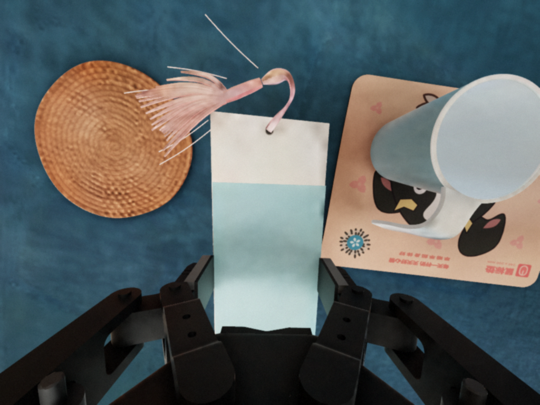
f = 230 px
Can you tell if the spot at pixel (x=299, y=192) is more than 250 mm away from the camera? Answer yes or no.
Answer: no
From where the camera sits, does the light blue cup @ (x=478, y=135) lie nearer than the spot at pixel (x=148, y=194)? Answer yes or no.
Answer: yes
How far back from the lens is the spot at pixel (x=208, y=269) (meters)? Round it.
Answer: 0.13 m
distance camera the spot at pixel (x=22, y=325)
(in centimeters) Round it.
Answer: 27 cm
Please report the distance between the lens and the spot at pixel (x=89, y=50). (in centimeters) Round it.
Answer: 23 cm
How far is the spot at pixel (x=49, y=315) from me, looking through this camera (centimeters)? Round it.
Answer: 27 cm
